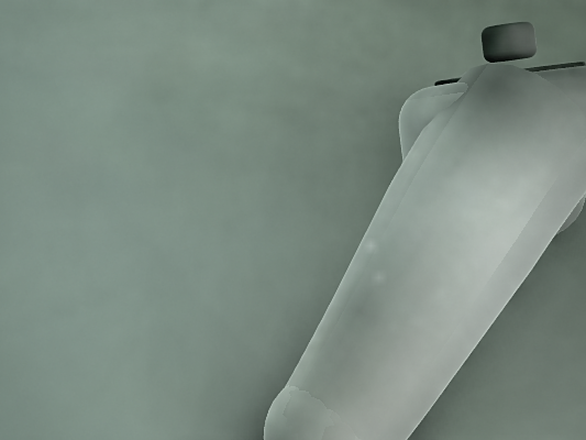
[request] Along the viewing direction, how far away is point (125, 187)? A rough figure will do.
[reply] 59 cm
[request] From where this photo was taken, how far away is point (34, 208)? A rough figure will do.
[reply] 59 cm
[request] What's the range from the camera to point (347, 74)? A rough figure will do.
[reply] 61 cm
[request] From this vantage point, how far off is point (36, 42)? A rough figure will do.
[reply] 62 cm
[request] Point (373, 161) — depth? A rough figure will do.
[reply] 60 cm
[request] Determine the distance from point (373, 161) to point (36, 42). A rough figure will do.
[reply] 9 cm
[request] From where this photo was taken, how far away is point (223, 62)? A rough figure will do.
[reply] 62 cm
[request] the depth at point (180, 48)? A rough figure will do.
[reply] 62 cm
